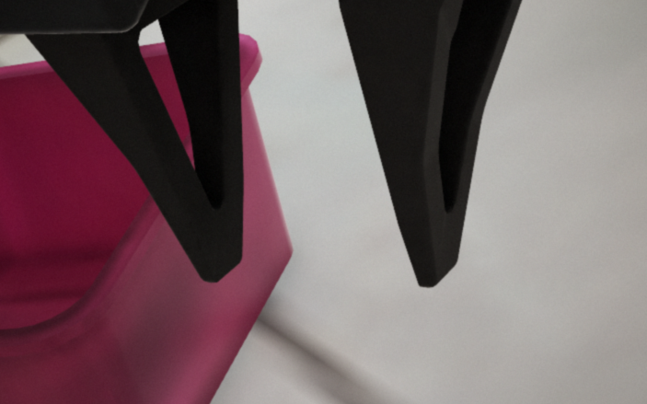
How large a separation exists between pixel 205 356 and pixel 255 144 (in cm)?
6.3

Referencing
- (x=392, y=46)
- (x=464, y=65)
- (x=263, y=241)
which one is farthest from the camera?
(x=263, y=241)

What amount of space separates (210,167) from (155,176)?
2.4 centimetres

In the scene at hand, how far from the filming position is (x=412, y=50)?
1.647ft

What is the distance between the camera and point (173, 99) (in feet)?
2.413

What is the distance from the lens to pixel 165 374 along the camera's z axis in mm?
668

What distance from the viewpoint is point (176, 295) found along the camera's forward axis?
674 millimetres

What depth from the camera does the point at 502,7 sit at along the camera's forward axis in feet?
1.782

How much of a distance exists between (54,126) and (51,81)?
0.015 meters

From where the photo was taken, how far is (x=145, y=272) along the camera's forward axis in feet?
2.163

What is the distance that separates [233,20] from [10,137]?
0.202 metres

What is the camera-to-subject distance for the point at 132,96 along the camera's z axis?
53.6cm

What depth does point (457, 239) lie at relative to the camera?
553 mm

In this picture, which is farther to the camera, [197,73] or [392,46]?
[197,73]

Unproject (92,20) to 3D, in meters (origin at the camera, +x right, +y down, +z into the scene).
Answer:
(-0.038, -0.030, 0.441)

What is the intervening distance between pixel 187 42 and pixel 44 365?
0.348 feet

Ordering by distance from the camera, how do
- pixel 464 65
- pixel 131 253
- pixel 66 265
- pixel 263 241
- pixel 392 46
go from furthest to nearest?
pixel 66 265
pixel 263 241
pixel 131 253
pixel 464 65
pixel 392 46

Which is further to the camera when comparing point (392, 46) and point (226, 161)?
point (226, 161)

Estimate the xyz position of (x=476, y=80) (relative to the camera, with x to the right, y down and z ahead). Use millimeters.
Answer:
(31, -25, 545)

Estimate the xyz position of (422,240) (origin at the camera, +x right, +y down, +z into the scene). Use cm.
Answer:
(2.0, 0.8, 53.6)

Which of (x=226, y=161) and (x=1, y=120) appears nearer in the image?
(x=226, y=161)

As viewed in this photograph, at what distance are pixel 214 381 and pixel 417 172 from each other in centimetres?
18.4

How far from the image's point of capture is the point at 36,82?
75.1 cm
